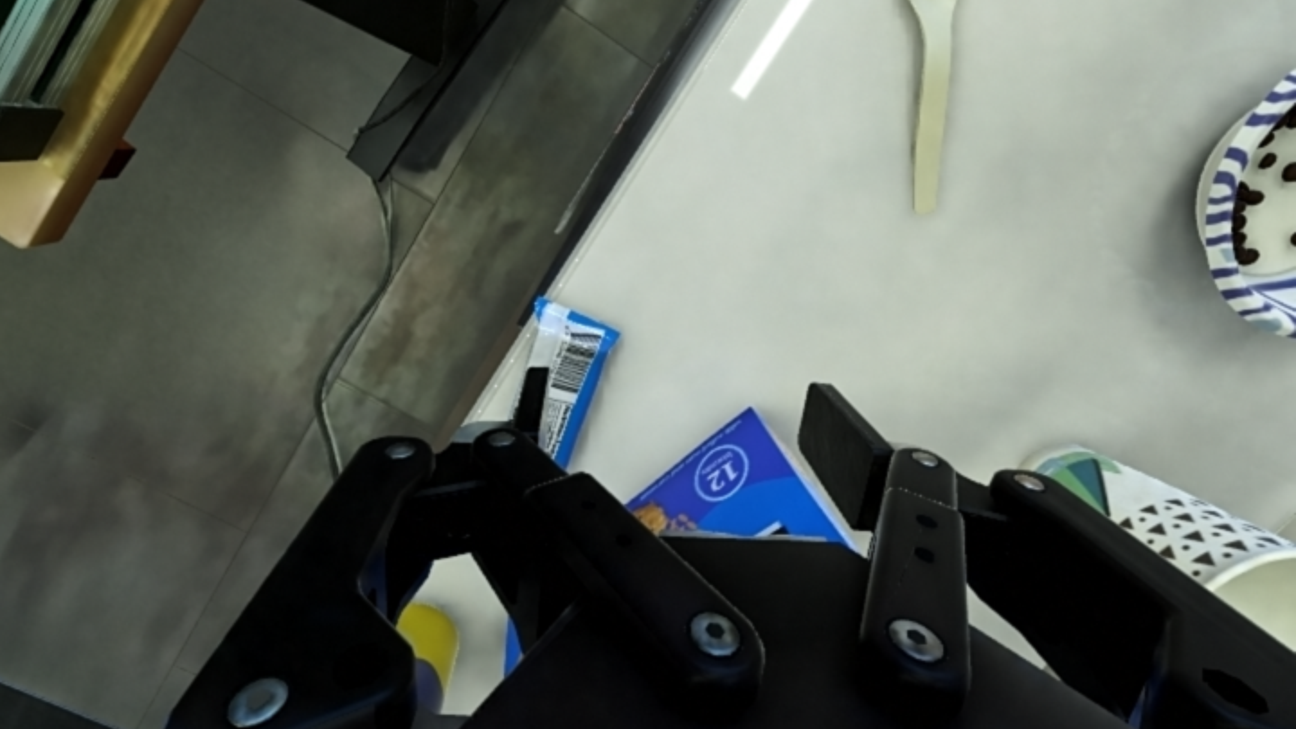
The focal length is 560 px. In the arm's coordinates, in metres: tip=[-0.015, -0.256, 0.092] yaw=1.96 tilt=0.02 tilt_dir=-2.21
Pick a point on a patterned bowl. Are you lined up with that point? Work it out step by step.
Patterned bowl: at (1255, 290)
Spot straight below the gripper: (635, 278)
Offset right in the picture ~ 0.331 m
Offset up in the picture ~ 0.021 m (measured parallel to the ground, though from here the point appears below the landing spot)
Picture right, in the arm's axes = (cos(yaw), sin(yaw)) = (cos(1.96), sin(1.96)) = (-0.379, 0.925)
Picture up, in the arm's axes = (-sin(yaw), cos(yaw)) = (-0.925, -0.379)
Move = offset right * picture right + offset up * picture up = 0.331 * (-0.379, 0.925) + 0.021 * (-0.925, -0.379) = (-0.145, 0.298) m
Target = tip + move = (-0.015, -0.256) + (-0.145, 0.298) = (-0.160, 0.042) m
Distance to move = sqrt((-0.145)**2 + 0.298**2) = 0.331 m
Lined up (within 0.02 m)? 0.331 >= 0.02, so no
